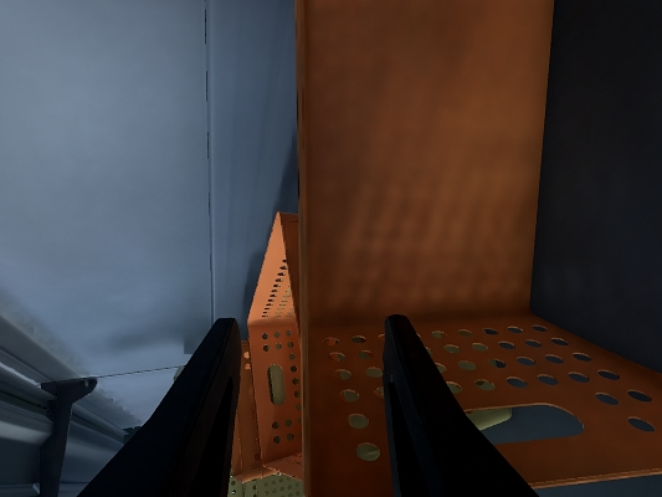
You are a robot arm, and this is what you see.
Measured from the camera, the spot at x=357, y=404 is 15.9 cm away.
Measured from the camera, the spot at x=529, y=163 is 23.1 cm away.
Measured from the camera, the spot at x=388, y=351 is 10.3 cm away.
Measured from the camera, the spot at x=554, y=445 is 14.1 cm away.
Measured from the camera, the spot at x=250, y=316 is 48.5 cm away.
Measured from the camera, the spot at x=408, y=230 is 22.5 cm away.
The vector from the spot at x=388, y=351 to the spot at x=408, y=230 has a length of 13.0 cm.
